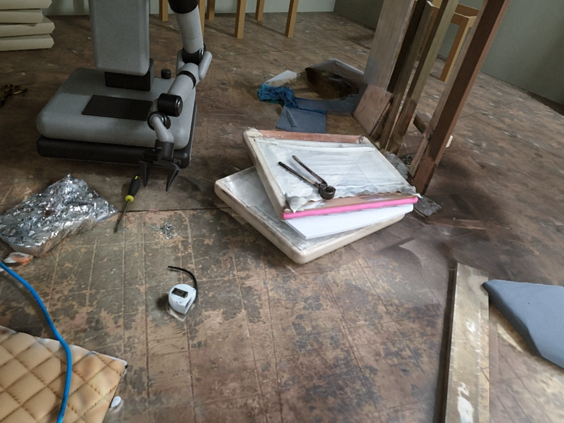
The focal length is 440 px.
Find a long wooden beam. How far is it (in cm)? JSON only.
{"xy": [464, 370], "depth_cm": 104.3}
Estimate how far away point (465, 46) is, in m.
1.528
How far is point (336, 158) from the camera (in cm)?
153.3
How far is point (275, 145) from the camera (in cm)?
154.6
